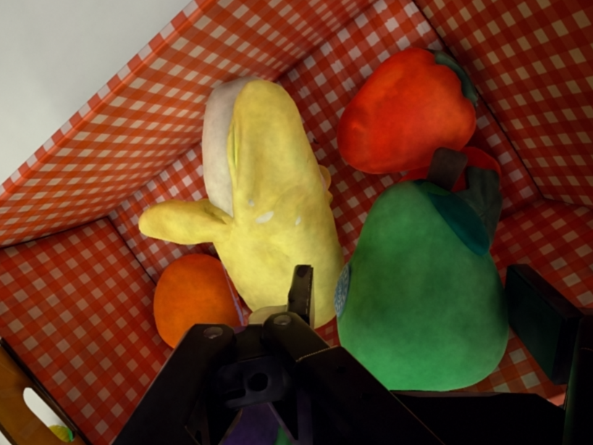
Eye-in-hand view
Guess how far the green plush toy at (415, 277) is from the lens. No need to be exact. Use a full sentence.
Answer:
The green plush toy at (415, 277) sits 6in from the camera.
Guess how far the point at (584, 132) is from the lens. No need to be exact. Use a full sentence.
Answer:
The point at (584, 132) sits 6in from the camera.
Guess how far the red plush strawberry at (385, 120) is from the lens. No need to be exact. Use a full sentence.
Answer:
The red plush strawberry at (385, 120) sits 7in from the camera.
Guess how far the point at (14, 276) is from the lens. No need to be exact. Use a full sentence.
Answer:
The point at (14, 276) sits 8in from the camera.
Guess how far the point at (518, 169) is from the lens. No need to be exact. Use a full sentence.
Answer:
The point at (518, 169) sits 8in from the camera.
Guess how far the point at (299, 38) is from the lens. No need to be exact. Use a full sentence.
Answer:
The point at (299, 38) sits 8in from the camera.
